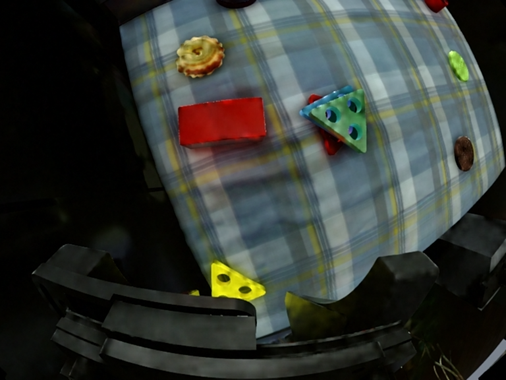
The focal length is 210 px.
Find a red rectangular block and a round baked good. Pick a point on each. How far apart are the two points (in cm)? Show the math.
Red rectangular block: pixel (193, 124), depth ≈ 13.9 cm
Round baked good: pixel (208, 52), depth ≈ 15.2 cm
Gap in the image plane ≈ 7.0 cm
Depth gap = 15.2 - 13.9 = 1.3 cm
Straight-line distance = √(gap in the image plane² + depth gap²) = √(7.0² + 1.3²) = 7.1 cm
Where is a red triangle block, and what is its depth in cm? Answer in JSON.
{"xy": [333, 147], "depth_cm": 16.3}
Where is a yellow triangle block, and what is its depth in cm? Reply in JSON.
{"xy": [222, 289], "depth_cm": 16.9}
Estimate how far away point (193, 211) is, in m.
0.17
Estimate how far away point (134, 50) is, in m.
0.16
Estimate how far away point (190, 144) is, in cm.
14.3
